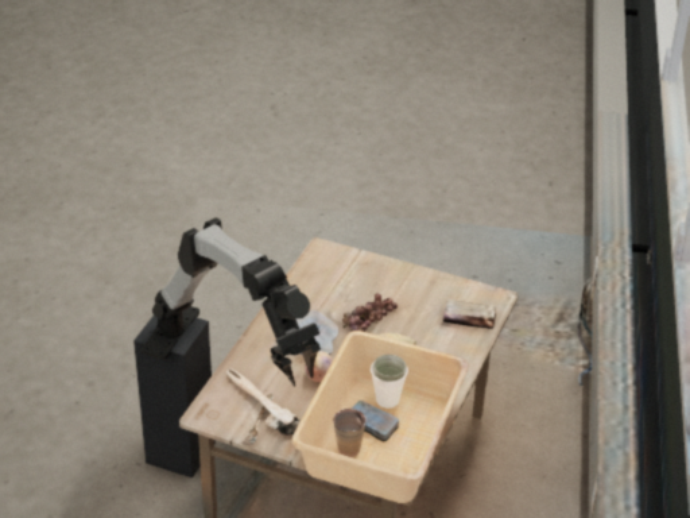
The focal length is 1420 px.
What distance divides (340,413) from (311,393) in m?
0.199

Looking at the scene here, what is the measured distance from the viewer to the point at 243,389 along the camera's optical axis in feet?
11.136

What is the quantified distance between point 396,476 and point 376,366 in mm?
374

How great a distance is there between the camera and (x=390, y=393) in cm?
332.5

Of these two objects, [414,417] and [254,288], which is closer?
[254,288]

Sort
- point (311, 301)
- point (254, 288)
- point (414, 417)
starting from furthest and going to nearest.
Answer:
point (311, 301) → point (414, 417) → point (254, 288)

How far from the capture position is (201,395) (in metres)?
3.394

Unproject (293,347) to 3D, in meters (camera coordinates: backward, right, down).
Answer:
(-3.065, -0.112, 0.191)

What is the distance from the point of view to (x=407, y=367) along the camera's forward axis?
11.116ft

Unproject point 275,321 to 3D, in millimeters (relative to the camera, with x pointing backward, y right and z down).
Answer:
(-3075, -151, 136)

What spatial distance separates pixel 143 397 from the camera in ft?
12.016

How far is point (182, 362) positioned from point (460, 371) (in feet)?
2.309

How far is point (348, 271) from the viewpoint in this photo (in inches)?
148.52

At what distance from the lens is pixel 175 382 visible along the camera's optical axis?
11.744 feet

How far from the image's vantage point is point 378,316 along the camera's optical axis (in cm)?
360.8

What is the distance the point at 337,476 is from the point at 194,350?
2.011 ft

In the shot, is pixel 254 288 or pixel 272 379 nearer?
pixel 254 288
